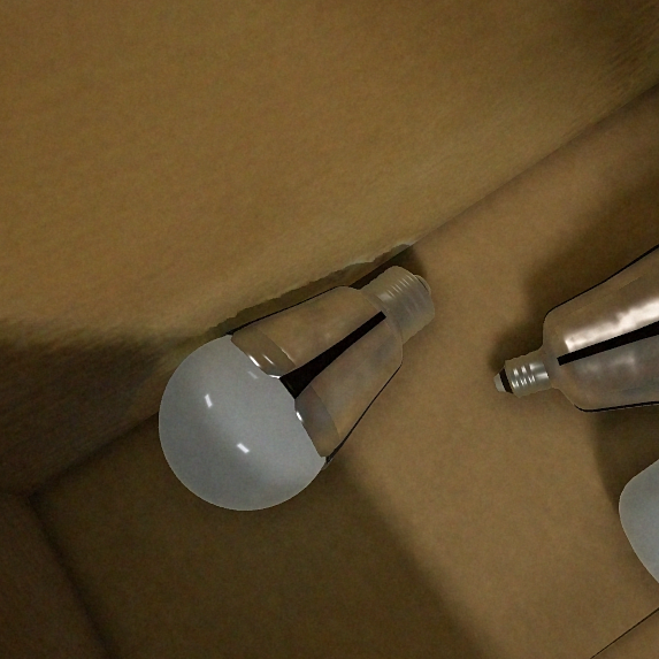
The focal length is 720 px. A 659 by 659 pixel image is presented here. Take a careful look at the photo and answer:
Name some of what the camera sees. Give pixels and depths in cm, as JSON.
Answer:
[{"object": "globe bulb", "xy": [265, 442], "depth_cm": 21.6}]

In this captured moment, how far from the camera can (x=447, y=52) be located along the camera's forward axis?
19.3 cm

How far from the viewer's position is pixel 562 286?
0.28 meters

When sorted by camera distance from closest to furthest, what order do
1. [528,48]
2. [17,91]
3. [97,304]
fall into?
1. [17,91]
2. [97,304]
3. [528,48]

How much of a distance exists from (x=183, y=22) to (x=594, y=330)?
0.520ft

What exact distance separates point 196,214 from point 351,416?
3.47 inches

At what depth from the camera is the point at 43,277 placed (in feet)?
0.56

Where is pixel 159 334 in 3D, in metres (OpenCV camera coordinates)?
(-0.054, 0.001, 0.228)

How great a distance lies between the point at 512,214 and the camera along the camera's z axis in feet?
0.94

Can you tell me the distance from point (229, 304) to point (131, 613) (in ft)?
0.39

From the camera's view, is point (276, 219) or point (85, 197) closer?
point (85, 197)

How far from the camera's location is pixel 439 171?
0.817ft

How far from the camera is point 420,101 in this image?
0.673 feet

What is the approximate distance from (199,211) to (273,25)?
2.15 inches

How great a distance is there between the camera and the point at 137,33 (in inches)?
5.15

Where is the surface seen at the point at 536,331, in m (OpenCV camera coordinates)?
(0.078, 0.001, 0.272)

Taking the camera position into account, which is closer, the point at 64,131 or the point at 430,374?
the point at 64,131

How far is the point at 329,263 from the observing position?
10.18 inches
